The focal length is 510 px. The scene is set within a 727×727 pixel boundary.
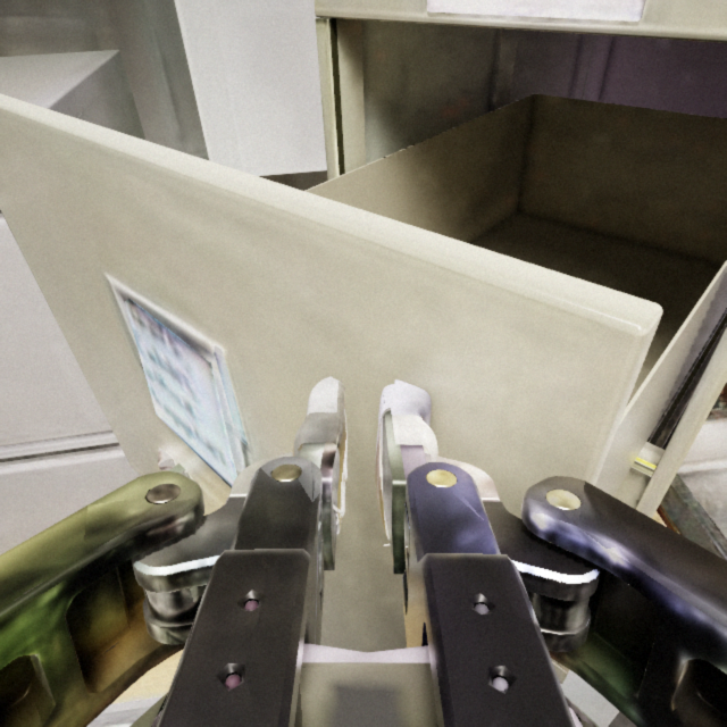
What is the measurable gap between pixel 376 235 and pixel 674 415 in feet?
2.26

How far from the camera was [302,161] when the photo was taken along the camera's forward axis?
955mm

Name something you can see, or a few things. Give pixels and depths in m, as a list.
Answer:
- paper note (189,410): 0.238 m

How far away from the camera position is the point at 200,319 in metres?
0.19

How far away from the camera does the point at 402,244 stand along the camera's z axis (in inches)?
4.15

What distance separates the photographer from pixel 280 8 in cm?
80.4

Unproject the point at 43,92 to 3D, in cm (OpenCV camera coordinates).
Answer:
(-34.0, -28.8, 54.7)

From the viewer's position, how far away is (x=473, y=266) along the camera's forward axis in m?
0.10

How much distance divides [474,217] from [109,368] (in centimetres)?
54.4

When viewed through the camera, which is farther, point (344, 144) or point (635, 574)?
point (344, 144)

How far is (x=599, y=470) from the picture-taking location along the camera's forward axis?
0.355 feet

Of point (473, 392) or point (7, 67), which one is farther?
point (7, 67)

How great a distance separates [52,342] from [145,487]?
535 millimetres

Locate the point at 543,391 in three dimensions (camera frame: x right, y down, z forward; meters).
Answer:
(0.035, 0.005, 0.099)

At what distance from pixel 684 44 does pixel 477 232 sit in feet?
1.61

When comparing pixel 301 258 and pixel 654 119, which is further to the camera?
pixel 654 119

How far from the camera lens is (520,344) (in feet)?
0.32

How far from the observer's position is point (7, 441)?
1.976ft
